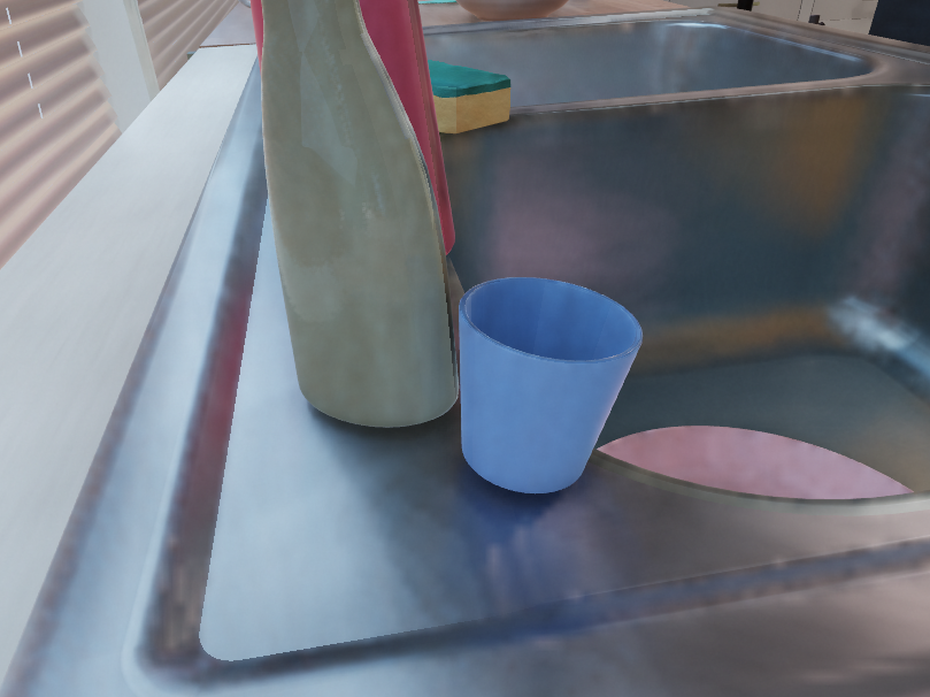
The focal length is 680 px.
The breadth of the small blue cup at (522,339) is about 3.3 cm.
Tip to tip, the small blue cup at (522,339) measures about 4.8 cm.
